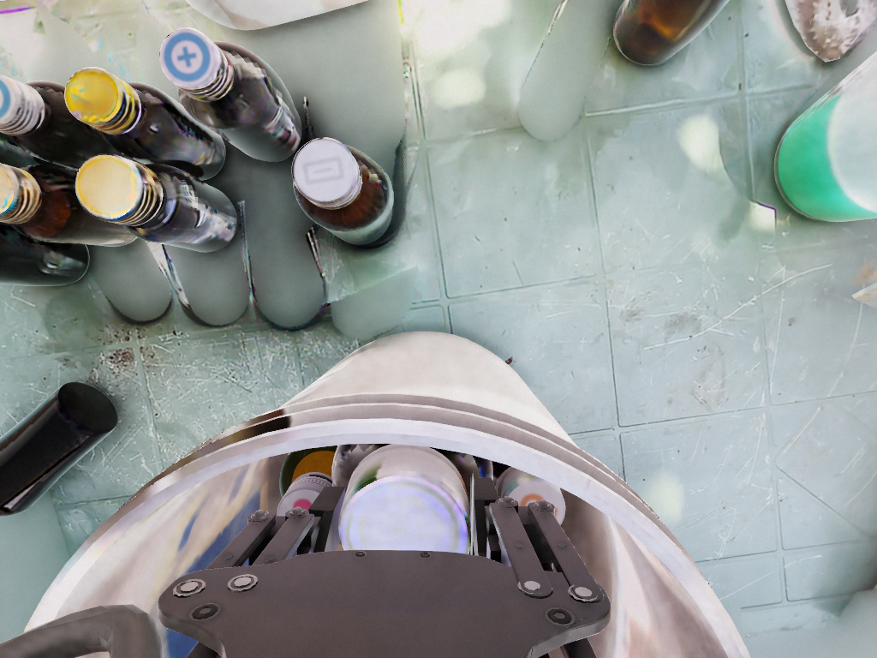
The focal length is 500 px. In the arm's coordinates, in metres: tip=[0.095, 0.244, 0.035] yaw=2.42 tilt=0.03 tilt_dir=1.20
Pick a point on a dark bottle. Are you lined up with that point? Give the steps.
Dark bottle: pixel (49, 445)
Where the gripper would land: (418, 416)
Error right in the image ≈ -0.231 m
Error up in the image ≈ -0.025 m
Image right, in the arm's axes = (cos(yaw), sin(yaw)) = (cos(2.42), sin(2.42)) = (-0.751, 0.661)
Image up, in the arm's axes = (-sin(yaw), cos(yaw)) = (-0.661, -0.751)
Move = error right · image right + error up · image up = -0.231 · (-0.751, 0.661) + (-0.025) · (-0.661, -0.751) = (0.190, -0.134) m
Target = tip + move = (0.095, 0.244) + (0.190, -0.134) = (0.285, 0.110) m
Distance to move = √(0.190² + (-0.134)²) = 0.232 m
Lined up (within 0.02 m)? 0.232 ≥ 0.02, so no
